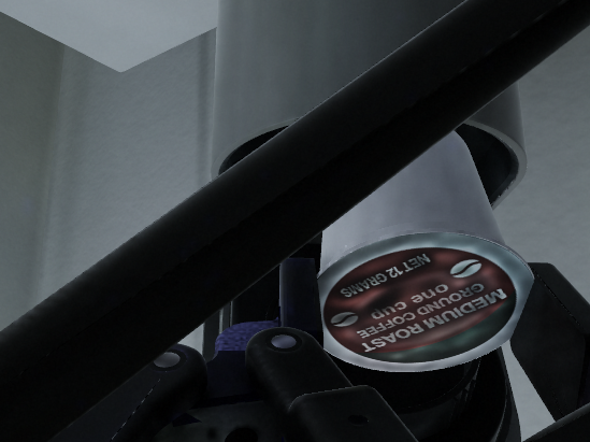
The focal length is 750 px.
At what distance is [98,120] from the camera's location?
1.085m

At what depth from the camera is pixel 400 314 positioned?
16.4 centimetres

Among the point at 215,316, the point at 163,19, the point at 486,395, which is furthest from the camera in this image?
the point at 163,19

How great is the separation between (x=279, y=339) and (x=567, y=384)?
0.187 ft

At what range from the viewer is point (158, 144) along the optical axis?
3.245 feet

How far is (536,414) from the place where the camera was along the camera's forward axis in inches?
24.11

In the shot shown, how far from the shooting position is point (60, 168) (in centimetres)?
111.1

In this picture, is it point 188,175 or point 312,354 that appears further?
point 188,175

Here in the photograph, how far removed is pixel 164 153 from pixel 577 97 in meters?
0.523

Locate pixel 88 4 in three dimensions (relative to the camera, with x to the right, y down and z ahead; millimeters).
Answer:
(-173, -181, 629)

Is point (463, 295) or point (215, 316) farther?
point (215, 316)

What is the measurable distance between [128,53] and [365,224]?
0.592m

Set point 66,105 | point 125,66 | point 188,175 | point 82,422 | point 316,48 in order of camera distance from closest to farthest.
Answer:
1. point 82,422
2. point 316,48
3. point 125,66
4. point 188,175
5. point 66,105

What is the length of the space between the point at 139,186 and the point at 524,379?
0.566 meters

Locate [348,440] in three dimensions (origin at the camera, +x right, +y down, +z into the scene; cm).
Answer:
(0.6, 2.6, 9.0)

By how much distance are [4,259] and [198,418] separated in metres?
0.997

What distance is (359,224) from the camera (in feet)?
0.520

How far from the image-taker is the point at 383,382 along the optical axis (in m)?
0.242

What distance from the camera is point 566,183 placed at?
648mm

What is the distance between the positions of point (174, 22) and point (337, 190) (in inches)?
26.04

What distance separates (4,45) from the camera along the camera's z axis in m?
1.102

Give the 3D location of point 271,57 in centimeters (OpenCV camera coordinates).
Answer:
(-0.7, -4.9, 22.7)
